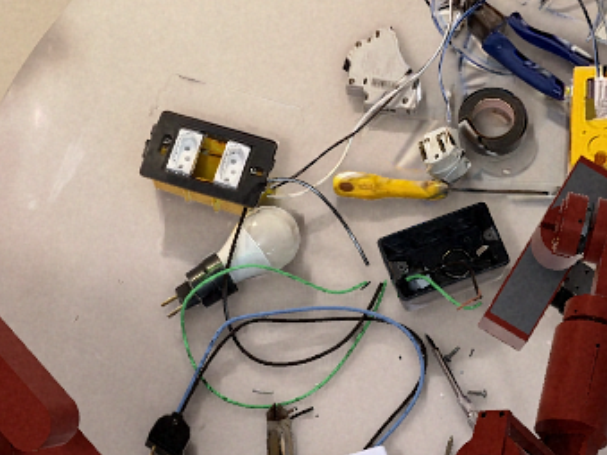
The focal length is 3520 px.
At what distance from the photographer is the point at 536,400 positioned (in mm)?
3223

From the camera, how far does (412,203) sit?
10.823ft

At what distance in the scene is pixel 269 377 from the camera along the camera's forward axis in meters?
3.241

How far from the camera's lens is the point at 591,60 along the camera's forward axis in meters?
3.326

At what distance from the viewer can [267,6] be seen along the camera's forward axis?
3.379 metres

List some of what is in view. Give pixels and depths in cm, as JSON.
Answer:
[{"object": "blue pliers", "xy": [504, 52], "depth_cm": 332.9}, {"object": "double socket", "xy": [192, 167], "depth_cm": 326.1}, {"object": "black open junction box", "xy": [473, 246], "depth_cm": 327.6}]

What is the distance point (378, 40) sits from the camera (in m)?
3.341

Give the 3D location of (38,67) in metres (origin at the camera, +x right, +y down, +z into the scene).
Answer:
(-0.254, -0.153, 3.365)

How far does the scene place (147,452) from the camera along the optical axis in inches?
126.74

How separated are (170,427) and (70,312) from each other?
0.513ft

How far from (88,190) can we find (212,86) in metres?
0.156

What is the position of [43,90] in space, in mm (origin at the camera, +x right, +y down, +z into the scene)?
(-248, -131, 3356)

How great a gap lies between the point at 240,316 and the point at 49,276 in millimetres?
190

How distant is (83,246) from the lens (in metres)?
3.296

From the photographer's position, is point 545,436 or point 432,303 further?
point 432,303

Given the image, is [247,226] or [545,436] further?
[247,226]

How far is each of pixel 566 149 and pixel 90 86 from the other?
45.6cm
